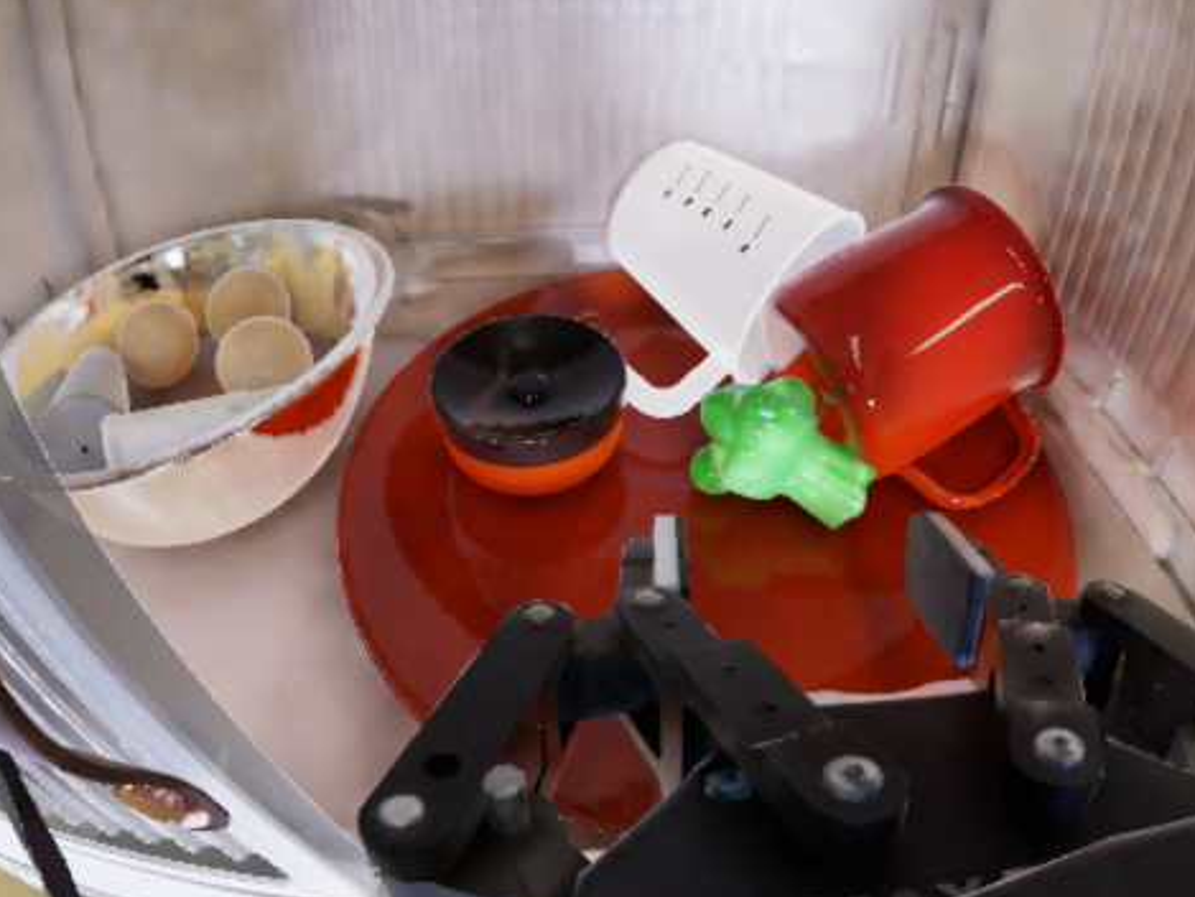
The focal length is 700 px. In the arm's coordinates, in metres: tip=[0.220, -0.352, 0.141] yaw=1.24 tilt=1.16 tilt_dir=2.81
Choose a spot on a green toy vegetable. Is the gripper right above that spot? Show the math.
Green toy vegetable: pixel (773, 419)
Going straight down, the gripper lands at: (767, 648)
Error right in the image ≈ 0.002 m
Error up in the image ≈ 0.052 m
Image right, in the arm's axes = (cos(yaw), sin(yaw)) = (cos(1.24), sin(1.24)) = (0.325, 0.946)
Image up, in the arm's axes = (-sin(yaw), cos(yaw)) = (-0.946, 0.325)
Move = error right × image right + error up × image up = 0.002 × (0.325, 0.946) + 0.052 × (-0.946, 0.325) = (-0.049, 0.019) m
Goal = tip + move = (0.220, -0.352) + (-0.049, 0.019) = (0.171, -0.333) m
Length of the move = √((-0.049)² + 0.019²) = 0.053 m
Lined up (within 0.02 m)? 0.053 ≥ 0.02, so no
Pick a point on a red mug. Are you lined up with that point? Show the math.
Red mug: pixel (959, 352)
Going straight down, the gripper lands at: (767, 648)
Error right in the image ≈ 0.061 m
Error up in the image ≈ 0.059 m
Image right, in the arm's axes = (cos(yaw), sin(yaw)) = (cos(1.24), sin(1.24)) = (0.325, 0.946)
Image up, in the arm's axes = (-sin(yaw), cos(yaw)) = (-0.946, 0.325)
Move = error right × image right + error up × image up = 0.061 × (0.325, 0.946) + 0.059 × (-0.946, 0.325) = (-0.036, 0.077) m
Goal = tip + move = (0.220, -0.352) + (-0.036, 0.077) = (0.184, -0.275) m
Length of the move = √((-0.036)² + 0.077²) = 0.085 m
Lined up (within 0.02 m)? 0.085 ≥ 0.02, so no
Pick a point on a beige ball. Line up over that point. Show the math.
Beige ball: pixel (146, 355)
Going straight down, the gripper lands at: (767, 648)
Error right in the image ≈ -0.250 m
Error up in the image ≈ 0.095 m
Image right, in the arm's axes = (cos(yaw), sin(yaw)) = (cos(1.24), sin(1.24)) = (0.325, 0.946)
Image up, in the arm's axes = (-sin(yaw), cos(yaw)) = (-0.946, 0.325)
Move = error right × image right + error up × image up = -0.250 × (0.325, 0.946) + 0.095 × (-0.946, 0.325) = (-0.171, -0.206) m
Goal = tip + move = (0.220, -0.352) + (-0.171, -0.206) = (0.049, -0.558) m
Length of the move = √((-0.171)² + (-0.206)²) = 0.268 m
Lined up before moving (within 0.02 m)? 0.268 ≥ 0.02, so no
